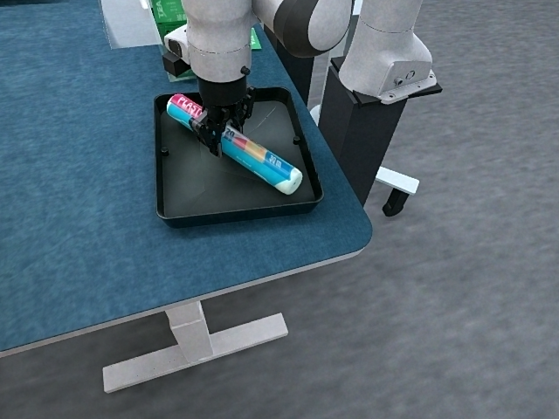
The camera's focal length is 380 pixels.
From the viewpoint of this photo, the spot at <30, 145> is 27.8 in away.
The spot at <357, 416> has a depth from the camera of 44.4 in.
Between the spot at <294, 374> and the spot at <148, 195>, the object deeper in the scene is the spot at <294, 374>.
